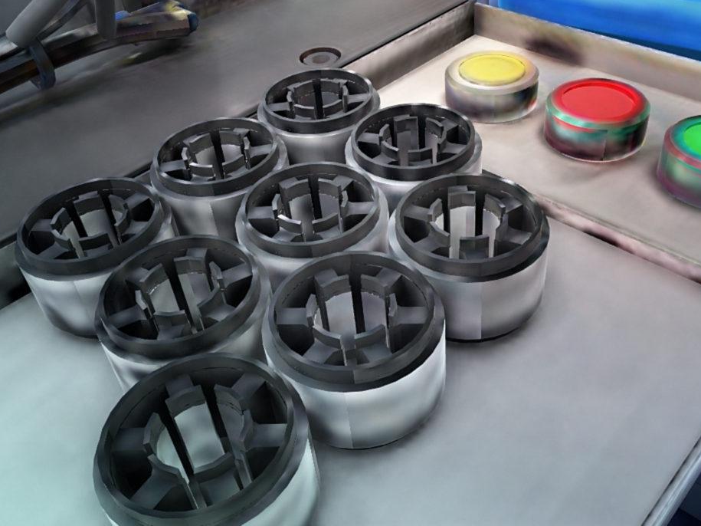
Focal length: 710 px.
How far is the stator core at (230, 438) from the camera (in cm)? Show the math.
Real span: about 3.5 cm
Endpoints: (99, 438), (311, 438)
Span in the image = 311 - 99 = 212 px
Depth = focal length * real span / span in the image = 710 * 3.5 / 212 = 11.7 cm
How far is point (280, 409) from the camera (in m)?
0.129
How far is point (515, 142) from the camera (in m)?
0.219
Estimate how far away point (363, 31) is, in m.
0.257
